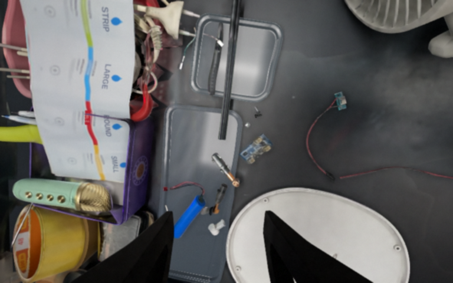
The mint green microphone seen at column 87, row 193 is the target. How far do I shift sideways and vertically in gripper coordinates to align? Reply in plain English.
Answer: The gripper should go 6.4 in left and 3.6 in down.
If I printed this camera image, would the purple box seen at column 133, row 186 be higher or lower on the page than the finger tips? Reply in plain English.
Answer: In the camera image, the purple box seen at column 133, row 186 appears higher than the finger tips.
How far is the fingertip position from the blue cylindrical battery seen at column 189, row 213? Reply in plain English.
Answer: Looks like 8.0 in.
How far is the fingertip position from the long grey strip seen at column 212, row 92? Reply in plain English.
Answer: Looks like 7.3 in.
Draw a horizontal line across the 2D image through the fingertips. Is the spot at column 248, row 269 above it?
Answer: No.
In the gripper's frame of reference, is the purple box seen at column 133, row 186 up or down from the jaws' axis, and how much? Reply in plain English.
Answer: Move 3.3 in down.
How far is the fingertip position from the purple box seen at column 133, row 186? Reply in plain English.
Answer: Looks like 8.1 in.
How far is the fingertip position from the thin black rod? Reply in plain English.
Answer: Looks like 9.1 in.
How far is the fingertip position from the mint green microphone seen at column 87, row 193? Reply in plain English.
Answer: Looks like 9.5 in.
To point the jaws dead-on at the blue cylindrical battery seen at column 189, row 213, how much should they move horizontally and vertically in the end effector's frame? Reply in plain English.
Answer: The sideways and vertical offset from the gripper's axis to the blue cylindrical battery seen at column 189, row 213 is 1.6 in left and 5.0 in down.
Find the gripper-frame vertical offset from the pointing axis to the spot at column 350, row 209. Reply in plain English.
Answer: The up/down move of the end effector in its own frame that lines it up with the spot at column 350, row 209 is 4.3 in down.
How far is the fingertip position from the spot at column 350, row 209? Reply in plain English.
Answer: Looks like 9.3 in.
